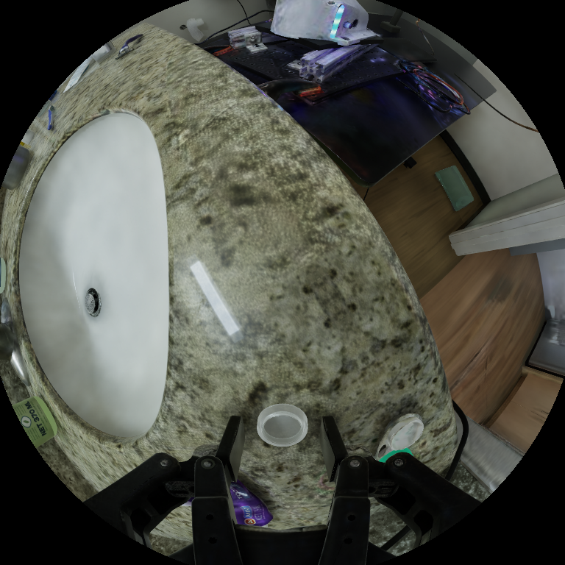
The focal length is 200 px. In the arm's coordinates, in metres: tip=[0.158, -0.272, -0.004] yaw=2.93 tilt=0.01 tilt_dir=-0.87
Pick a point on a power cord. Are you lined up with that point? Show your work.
Power cord: at (457, 411)
Spot straight below the gripper: (282, 422)
Error right in the picture: about 0.194 m
Error up in the picture: about -0.055 m (measured parallel to the ground, though from here the point appears above the landing spot)
Picture right, in the arm's axes = (cos(yaw), sin(yaw)) = (cos(2.93), sin(2.93)) = (-0.978, 0.210)
Picture up, in the arm's axes = (-sin(yaw), cos(yaw)) = (-0.210, -0.978)
Move = error right * picture right + error up * picture up = 0.194 * (-0.978, 0.210) + (-0.055) * (-0.210, -0.978) = (-0.178, 0.095) m
Goal = tip + move = (0.158, -0.272) + (-0.178, 0.095) = (-0.020, -0.177) m
Length of the move = sqrt((-0.178)^2 + 0.095^2) = 0.202 m
Lined up (within 0.02 m)? 0.202 >= 0.02, so no
